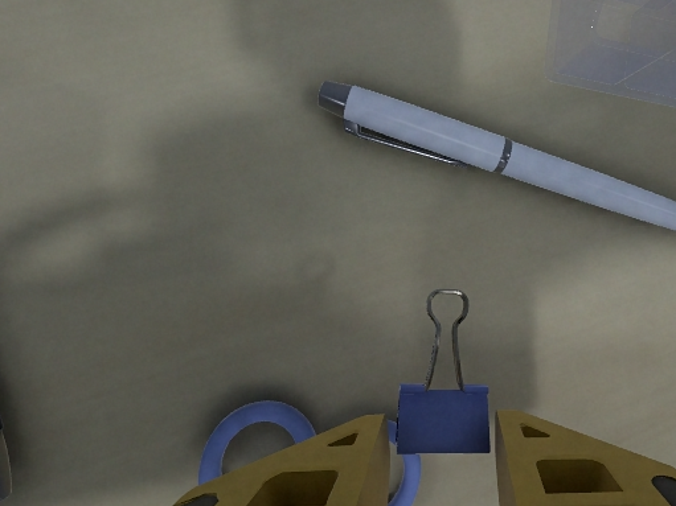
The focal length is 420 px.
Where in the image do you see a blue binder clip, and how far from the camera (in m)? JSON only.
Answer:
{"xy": [418, 416], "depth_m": 0.089}

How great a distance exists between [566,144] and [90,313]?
15.8cm

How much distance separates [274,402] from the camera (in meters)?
0.14

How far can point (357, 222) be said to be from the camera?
0.461 ft

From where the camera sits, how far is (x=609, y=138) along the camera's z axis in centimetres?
13.0

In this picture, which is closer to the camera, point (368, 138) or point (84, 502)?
point (368, 138)

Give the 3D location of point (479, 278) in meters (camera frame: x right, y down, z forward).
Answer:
(0.050, 0.009, 0.138)

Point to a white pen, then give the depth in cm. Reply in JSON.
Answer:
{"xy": [610, 197], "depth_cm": 12.1}

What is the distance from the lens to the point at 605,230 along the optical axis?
0.434 feet

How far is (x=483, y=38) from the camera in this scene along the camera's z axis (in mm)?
133

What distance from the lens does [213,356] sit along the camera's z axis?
0.482 ft

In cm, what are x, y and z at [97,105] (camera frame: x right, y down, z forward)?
(-6.5, -4.4, 14.6)

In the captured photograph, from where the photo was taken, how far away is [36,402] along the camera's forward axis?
15.2 cm

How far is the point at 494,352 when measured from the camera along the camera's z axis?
0.14 meters

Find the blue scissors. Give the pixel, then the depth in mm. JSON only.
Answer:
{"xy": [213, 463], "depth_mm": 141}

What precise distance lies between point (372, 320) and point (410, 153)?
0.06 metres

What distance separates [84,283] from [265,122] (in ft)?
0.23

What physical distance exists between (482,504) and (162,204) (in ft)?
0.46
